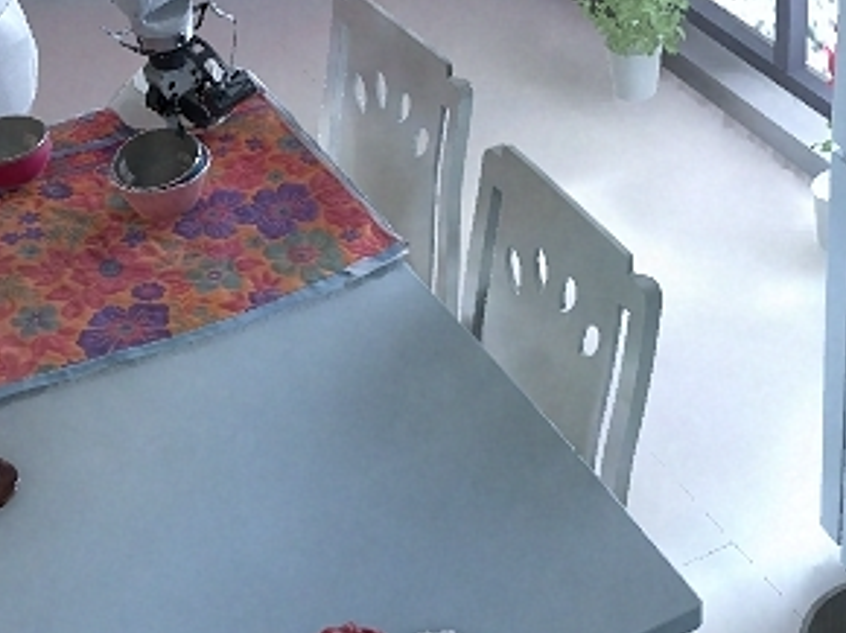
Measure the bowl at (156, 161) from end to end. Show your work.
Physical span ≈ 12.0 cm
Edge pixels: (114, 173), (197, 146)
Apparent span = √((197 − 114)² + (173 − 146)²) = 87 px
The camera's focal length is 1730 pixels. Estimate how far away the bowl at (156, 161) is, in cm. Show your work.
Distance from the camera = focal length × physical span ÷ apparent span = 1730 × 12.0 ÷ 87 = 238.6 cm
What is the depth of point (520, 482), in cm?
190.4
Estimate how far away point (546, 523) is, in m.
1.850
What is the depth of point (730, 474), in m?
2.959
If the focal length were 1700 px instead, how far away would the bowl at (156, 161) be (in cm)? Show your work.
Distance from the camera = focal length × physical span ÷ apparent span = 1700 × 12.0 ÷ 87 = 234.5 cm
